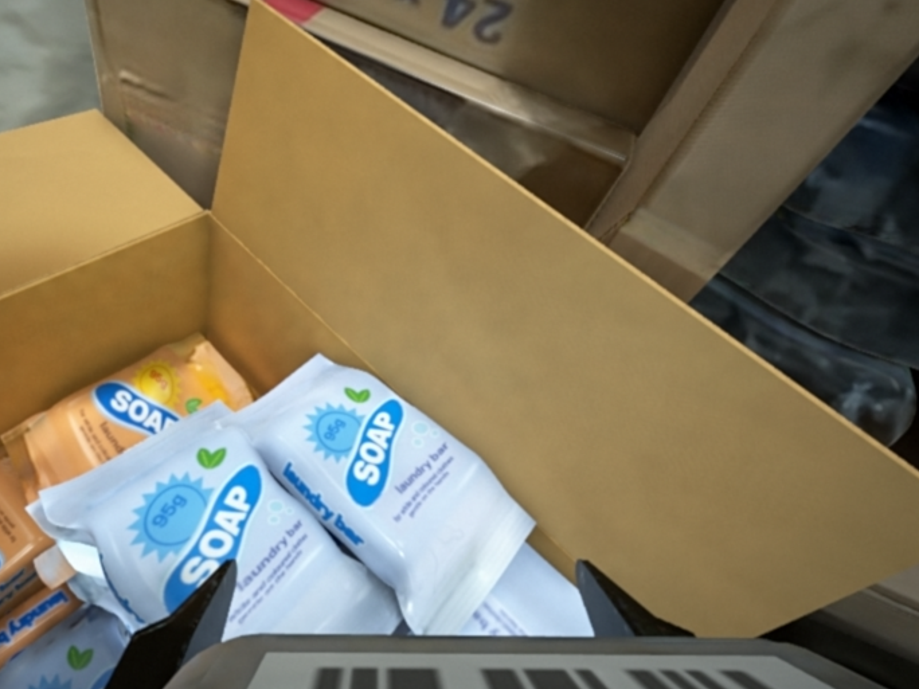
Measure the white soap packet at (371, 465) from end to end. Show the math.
Physical span ≈ 14.3 cm
Endpoints: (288, 377), (489, 590)
Span in the image = √((489 − 288)² + (590 − 377)²) = 293 px
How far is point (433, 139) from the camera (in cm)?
24.8
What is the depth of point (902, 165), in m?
0.28
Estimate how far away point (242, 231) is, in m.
0.35
